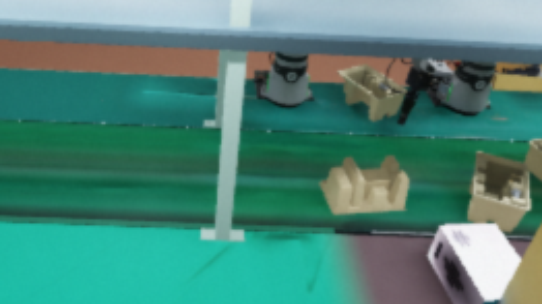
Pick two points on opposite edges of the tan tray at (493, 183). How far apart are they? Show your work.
Physical size ≈ 15.8 cm
Edges: (469, 186), (529, 198)
Apparent size = √((529 − 469)² + (198 − 186)²) = 61 px
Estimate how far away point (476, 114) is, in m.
1.967
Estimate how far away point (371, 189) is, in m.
1.536
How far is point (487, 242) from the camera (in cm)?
128.5
